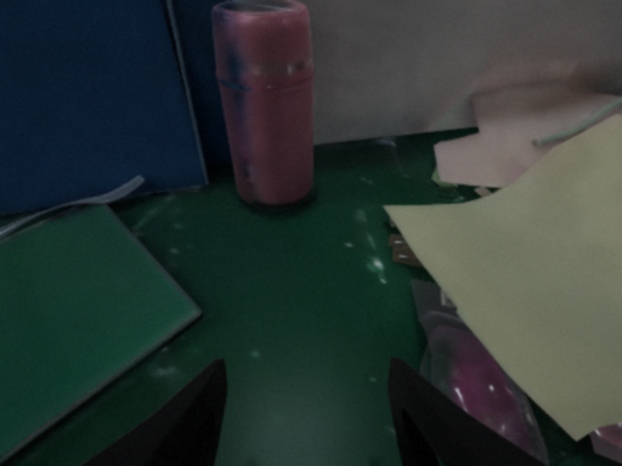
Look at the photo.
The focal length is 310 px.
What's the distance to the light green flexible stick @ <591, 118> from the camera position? about 13.2in
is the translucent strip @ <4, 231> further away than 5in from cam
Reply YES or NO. YES
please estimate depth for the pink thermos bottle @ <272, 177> about 9.9in
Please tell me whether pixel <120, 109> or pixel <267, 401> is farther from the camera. pixel <120, 109>
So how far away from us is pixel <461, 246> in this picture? about 8.9in
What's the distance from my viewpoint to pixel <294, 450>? about 5.9in
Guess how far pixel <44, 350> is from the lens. about 6.9in
